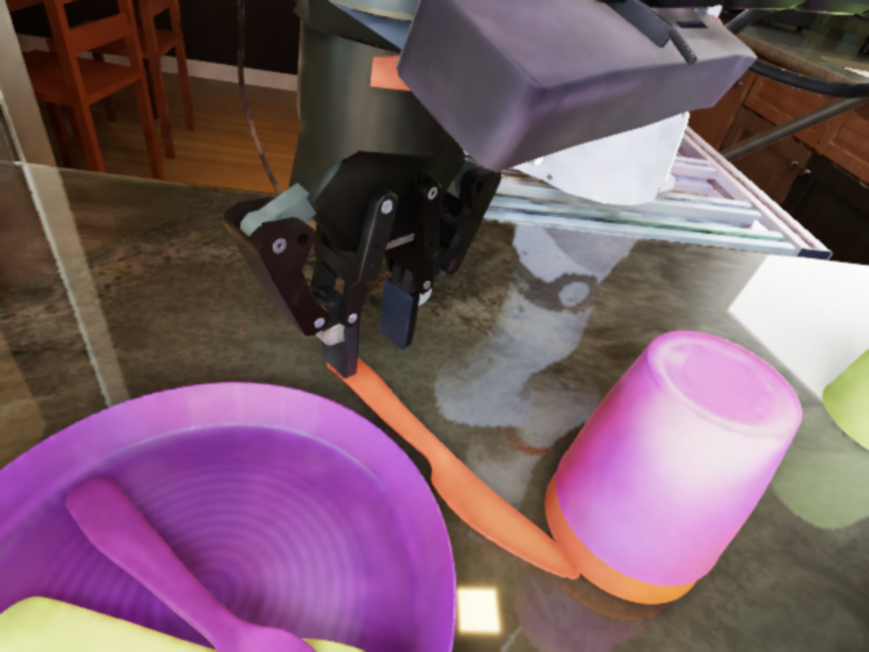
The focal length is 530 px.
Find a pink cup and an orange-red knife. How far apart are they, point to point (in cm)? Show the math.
Pink cup: at (653, 463), depth ≈ 18.9 cm
Orange-red knife: at (444, 463), depth ≈ 26.1 cm
Offset in the image plane ≈ 7.6 cm
Depth offset = 26.1 − 18.9 = 7.2 cm
Distance = √(offset in the image plane² + depth offset²) = √(7.6² + 7.2²) = 10.5 cm
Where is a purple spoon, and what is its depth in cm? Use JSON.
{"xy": [117, 534], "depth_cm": 20.4}
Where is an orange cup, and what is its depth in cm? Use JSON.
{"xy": [556, 515], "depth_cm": 24.2}
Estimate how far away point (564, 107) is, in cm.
11.2
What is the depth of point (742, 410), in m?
0.182
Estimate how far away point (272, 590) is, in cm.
20.5
